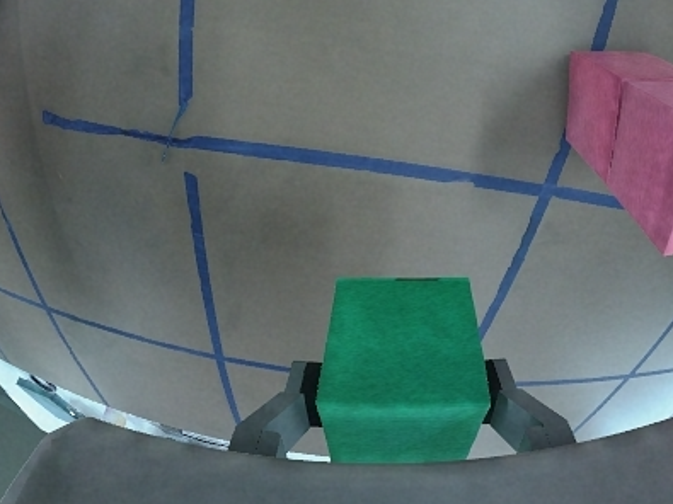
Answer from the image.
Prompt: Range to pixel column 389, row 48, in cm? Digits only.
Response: 19.4

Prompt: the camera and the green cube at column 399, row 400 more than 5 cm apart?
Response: yes

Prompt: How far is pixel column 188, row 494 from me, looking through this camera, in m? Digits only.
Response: 0.077

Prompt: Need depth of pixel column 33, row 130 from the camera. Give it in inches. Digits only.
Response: 9.7

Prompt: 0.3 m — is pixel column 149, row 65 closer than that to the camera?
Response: yes

